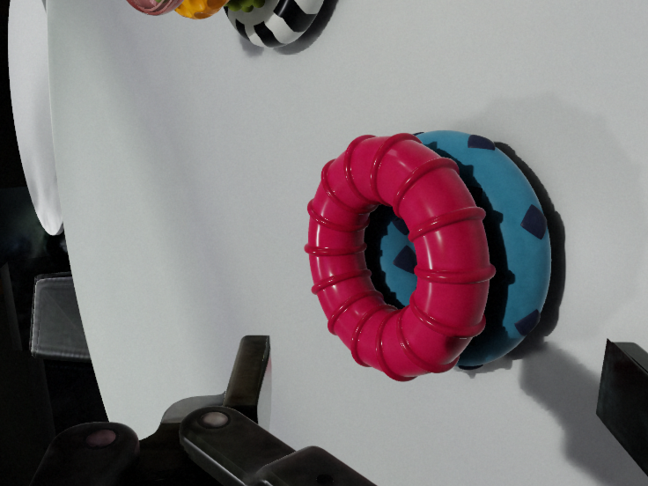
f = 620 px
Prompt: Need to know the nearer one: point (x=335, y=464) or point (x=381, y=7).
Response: Point (x=335, y=464)

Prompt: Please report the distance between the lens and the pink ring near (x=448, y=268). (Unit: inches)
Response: Around 7.9 inches

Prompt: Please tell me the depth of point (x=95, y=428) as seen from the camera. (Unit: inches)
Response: Around 4.2 inches

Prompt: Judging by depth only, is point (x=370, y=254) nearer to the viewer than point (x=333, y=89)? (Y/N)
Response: Y

